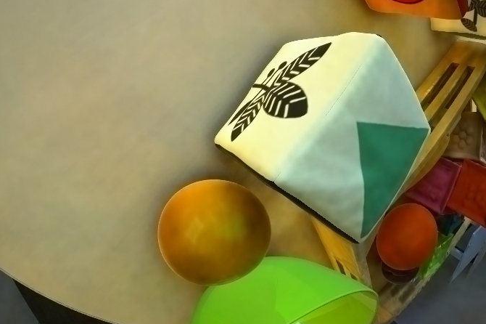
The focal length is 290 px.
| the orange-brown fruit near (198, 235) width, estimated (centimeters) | 6.0 |
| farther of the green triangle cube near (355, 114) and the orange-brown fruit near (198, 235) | orange-brown fruit |
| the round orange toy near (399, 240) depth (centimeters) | 22.7 |
